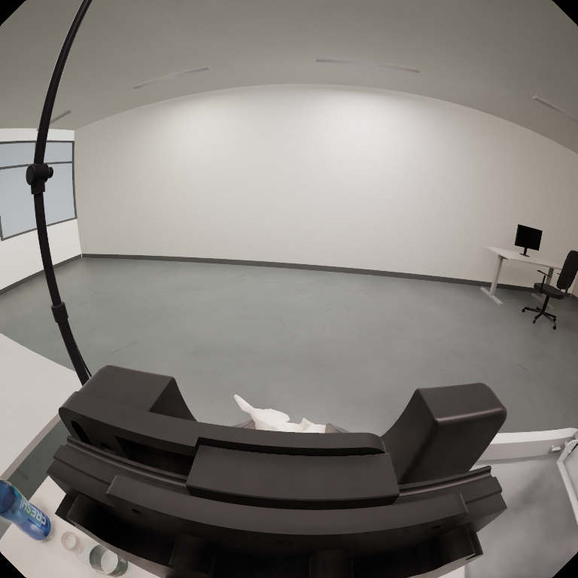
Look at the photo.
Q1. For point column 508, row 448 and point column 196, row 494, how much farther from the camera is the first? Round it. Tell me briefly.
A1. by 15 cm

Q2. distance between point column 316, row 478 and point column 274, row 408? Round it. Tell me briefly.
A2. Best guess: 172 cm.

Q3. Compute the depth of point column 323, row 417 in camera coordinates. Round it. Tell me briefly.
A3. Estimated at 152 cm.

Q4. What's the distance to point column 316, row 478 from the camera position? Round it. Tell me briefly.
A4. Around 3 cm.

Q5. Depth-wise, point column 371, row 476 or point column 31, row 385: which comes first? Answer in a sentence.
A5. Point column 371, row 476 is nearer the lens.

Q6. Give the depth of point column 274, row 408 relative to the camera. Round it. Tell me briefly.
A6. 159 cm, roughly.

Q7. Distance of point column 31, row 385 relative to point column 371, row 476? Round it. Tell me briefly.
A7. About 108 cm apart.

